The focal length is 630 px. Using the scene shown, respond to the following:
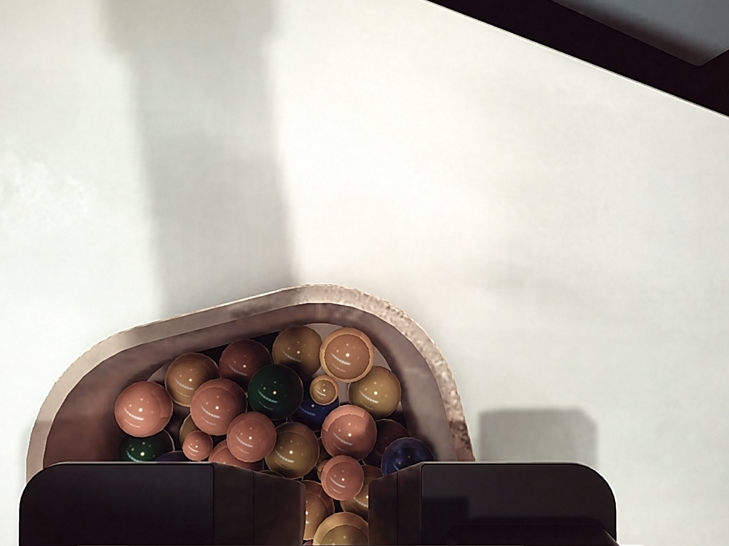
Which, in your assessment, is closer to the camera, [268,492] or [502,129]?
[268,492]

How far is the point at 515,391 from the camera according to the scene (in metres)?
0.222

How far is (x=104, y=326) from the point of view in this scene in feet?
0.719

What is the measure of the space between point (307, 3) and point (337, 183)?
0.215 ft

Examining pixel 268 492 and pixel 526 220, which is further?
pixel 526 220

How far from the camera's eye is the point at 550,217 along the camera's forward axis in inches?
8.82

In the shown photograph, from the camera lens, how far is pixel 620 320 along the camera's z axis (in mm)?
224

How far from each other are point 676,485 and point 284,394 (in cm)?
14.5

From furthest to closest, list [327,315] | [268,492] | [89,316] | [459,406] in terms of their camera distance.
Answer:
[89,316] → [327,315] → [459,406] → [268,492]

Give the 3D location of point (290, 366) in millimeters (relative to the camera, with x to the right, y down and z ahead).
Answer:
(-24, 30, 200)

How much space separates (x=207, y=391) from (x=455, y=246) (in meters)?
0.098

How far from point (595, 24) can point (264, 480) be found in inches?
33.06

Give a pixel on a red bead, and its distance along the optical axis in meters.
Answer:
(347, 472), 0.180 meters

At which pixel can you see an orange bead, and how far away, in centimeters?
[336,349], 19.3 centimeters

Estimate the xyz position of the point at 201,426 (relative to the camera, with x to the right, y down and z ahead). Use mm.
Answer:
(-49, 46, 189)

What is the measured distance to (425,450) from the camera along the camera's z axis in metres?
0.188

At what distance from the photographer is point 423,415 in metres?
0.192

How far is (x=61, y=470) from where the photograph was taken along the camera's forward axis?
0.093 metres

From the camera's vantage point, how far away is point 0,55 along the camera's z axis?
0.221 metres

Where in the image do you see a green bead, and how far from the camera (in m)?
(281, 392), 0.187 m
